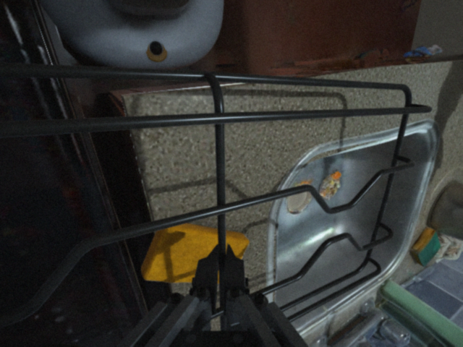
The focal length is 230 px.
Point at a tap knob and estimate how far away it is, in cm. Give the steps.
Location: (391, 330)
Edge pixels: (389, 341), (401, 325)
Size in pixels = √((401 − 389)² + (341 − 325)²) = 20 px
Actual size ≈ 4.6 cm
Depth = focal length × actual size ÷ size in pixels = 230 × 4.6 ÷ 20 = 52.9 cm
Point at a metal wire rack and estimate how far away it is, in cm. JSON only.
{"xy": [17, 71], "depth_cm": 10.2}
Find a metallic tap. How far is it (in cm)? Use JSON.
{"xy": [375, 323], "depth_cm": 52.8}
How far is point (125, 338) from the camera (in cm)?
9.1
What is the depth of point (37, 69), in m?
0.10
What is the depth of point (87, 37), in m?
0.66
